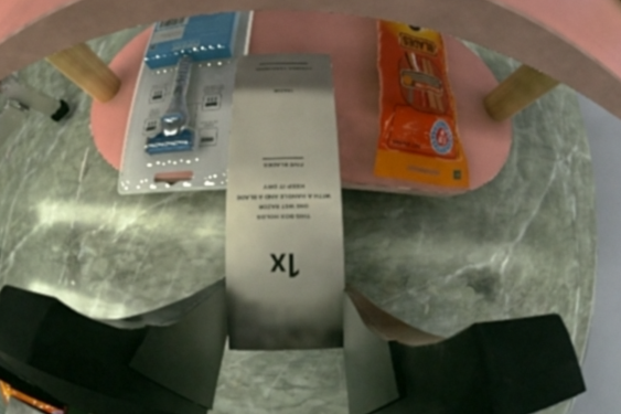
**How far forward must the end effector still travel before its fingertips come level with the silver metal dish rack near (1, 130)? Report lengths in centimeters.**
10.1 cm

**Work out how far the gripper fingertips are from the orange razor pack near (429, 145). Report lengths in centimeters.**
14.2 cm

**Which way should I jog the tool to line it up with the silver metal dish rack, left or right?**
Left

